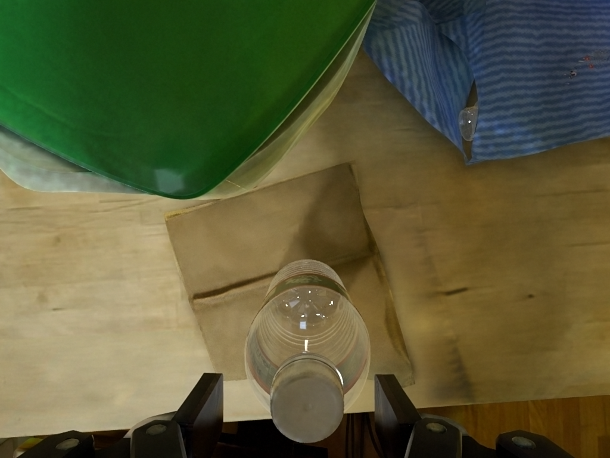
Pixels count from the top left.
Which one is less deep in the scene, the water bottle at column 326, row 324 or the surface at column 299, row 179? Format: JSON
Answer:
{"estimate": "water bottle at column 326, row 324"}
which is deeper the surface at column 470, row 102 or the surface at column 330, row 281
Format: JSON
Answer:
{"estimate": "surface at column 470, row 102"}
Tell me how far into the scene the surface at column 164, row 45 sits, measured from the camera. Use meters. Round it. Format: JSON
Answer:
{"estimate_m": 0.11}
